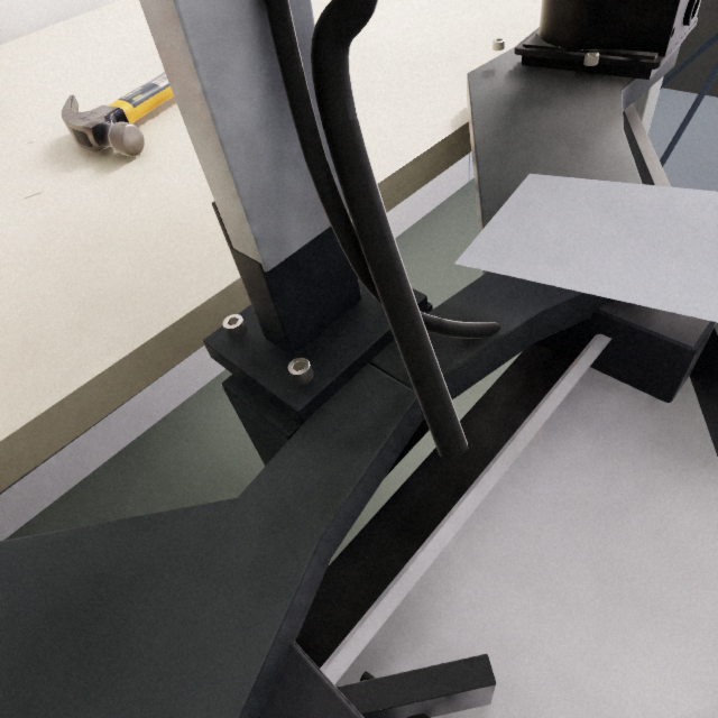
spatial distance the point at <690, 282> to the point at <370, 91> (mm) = 331
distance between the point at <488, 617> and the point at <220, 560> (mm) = 95
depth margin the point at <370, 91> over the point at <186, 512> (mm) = 260
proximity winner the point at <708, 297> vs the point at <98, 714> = point at <98, 714>
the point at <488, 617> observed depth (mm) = 184
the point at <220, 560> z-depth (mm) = 162
